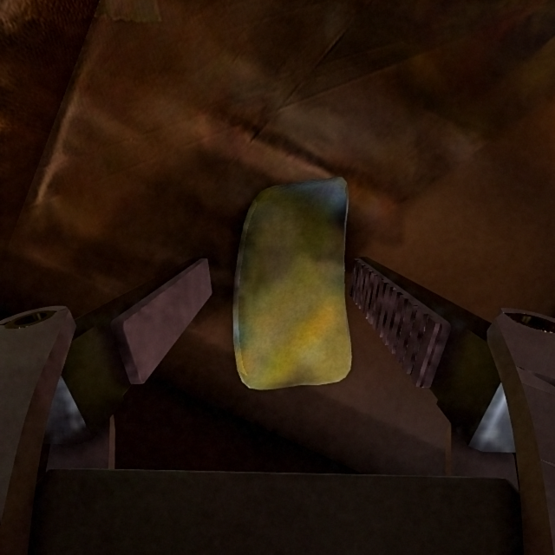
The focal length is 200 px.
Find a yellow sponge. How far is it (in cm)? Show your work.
Position in the image: (280, 244)
Edge pixels: (289, 183), (292, 386)
Apparent span = √((292 - 289)² + (386 - 183)²) = 203 px
Real span ≈ 9.7 cm
Distance = focal length × real span / apparent span = 200 × 9.7 / 203 = 9.6 cm
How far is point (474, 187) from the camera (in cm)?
11.7
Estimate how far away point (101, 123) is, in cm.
11.8
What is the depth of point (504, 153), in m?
0.12
